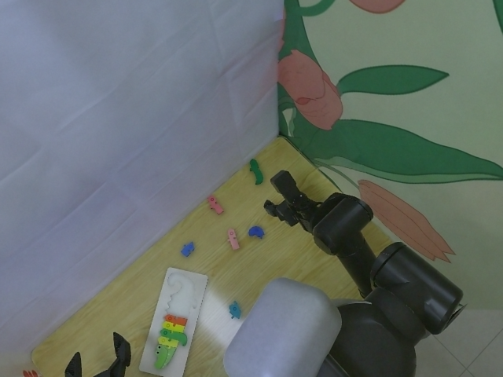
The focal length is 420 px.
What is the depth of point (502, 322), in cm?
188.0
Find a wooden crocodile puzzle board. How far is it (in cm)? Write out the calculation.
Position in the image: (187, 283)
Endpoints: (153, 317), (194, 328)
Apparent size = √((194 − 153)² + (328 − 317)²) = 42 px
Actual size ≈ 12.6 cm
Depth = focal length × actual size / apparent size = 420 × 12.6 / 42 = 126.0 cm
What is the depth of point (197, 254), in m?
1.273
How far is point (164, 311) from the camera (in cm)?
122.4
